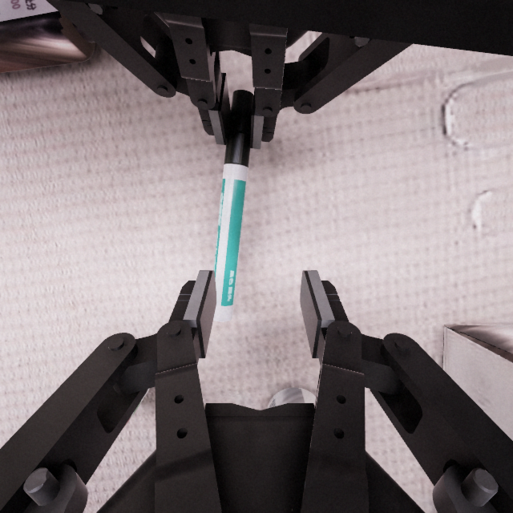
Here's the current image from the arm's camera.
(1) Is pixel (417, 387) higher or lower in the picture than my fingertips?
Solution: Lower
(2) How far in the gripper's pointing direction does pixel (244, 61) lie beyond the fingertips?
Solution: Roughly 143 mm
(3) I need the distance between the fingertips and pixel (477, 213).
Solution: Roughly 197 mm
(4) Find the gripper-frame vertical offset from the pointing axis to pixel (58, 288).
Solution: 55 mm down
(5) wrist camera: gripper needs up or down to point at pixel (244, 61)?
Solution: Up
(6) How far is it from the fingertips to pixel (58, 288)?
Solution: Roughly 187 mm
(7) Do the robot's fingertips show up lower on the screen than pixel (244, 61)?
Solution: Yes
